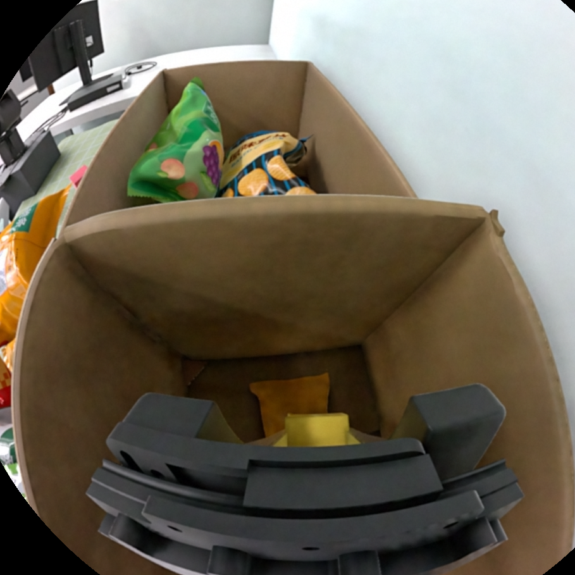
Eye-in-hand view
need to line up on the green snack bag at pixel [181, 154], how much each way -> Left 11.4 cm; up 18.4 cm
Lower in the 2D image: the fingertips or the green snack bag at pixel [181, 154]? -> The fingertips
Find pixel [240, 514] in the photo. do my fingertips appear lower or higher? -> Higher
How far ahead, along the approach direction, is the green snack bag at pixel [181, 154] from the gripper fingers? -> ~10.0 cm
